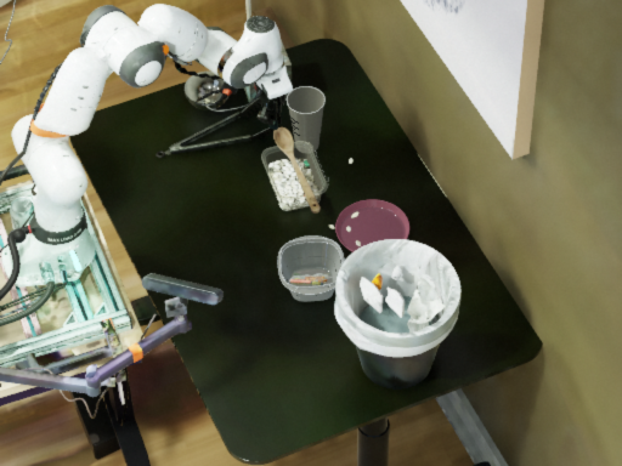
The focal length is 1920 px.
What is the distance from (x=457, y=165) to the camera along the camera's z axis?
15.521 ft

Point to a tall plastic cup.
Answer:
[304,103]

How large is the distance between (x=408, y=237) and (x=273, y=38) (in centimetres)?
61.9

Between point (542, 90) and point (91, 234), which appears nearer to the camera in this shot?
point (542, 90)

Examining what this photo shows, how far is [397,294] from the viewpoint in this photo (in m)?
4.327

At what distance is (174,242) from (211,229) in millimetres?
100

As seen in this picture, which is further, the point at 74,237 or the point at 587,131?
the point at 74,237

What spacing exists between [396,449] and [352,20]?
1176mm

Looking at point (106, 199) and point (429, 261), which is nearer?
point (429, 261)

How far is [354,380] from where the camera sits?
4.518 meters

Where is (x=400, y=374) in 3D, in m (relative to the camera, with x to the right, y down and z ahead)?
(0.206, 0.326, 4.430)

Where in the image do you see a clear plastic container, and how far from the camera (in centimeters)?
(310, 155), 490.8 centimeters

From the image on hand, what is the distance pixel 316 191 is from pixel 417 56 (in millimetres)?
429

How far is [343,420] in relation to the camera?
444.5cm

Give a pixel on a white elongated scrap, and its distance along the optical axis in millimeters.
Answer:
(371, 297), 4356 millimeters

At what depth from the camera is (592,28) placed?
374.3cm

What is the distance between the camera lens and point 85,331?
451.2 centimetres

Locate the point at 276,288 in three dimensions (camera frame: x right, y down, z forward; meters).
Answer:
(-0.085, 0.135, 4.701)

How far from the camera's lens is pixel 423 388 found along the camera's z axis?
4499 mm

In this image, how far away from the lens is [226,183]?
4.925 meters

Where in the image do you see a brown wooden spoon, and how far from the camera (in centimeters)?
[282, 140], 492.2 centimeters
